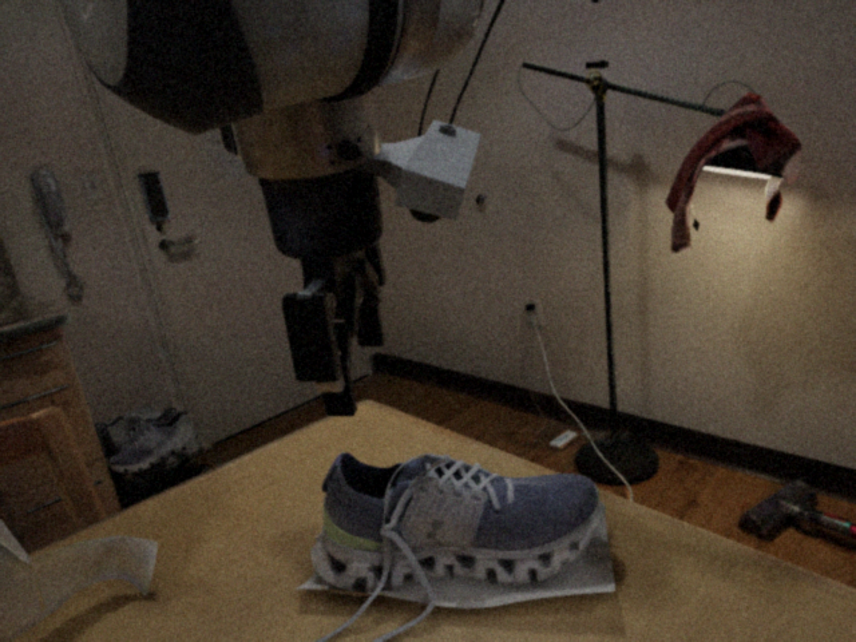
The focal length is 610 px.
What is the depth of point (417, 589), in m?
0.541
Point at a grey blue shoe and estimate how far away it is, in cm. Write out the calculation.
Position in the image: (472, 515)
Edge pixels: (323, 521), (596, 526)
Span in the image = √((596 − 323)² + (526 − 521)²) = 273 px
True span ≈ 24.2 cm
Depth = focal length × true span ÷ span in the image = 610 × 24.2 ÷ 273 = 54.1 cm
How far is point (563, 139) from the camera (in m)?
2.055
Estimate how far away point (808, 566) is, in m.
1.524
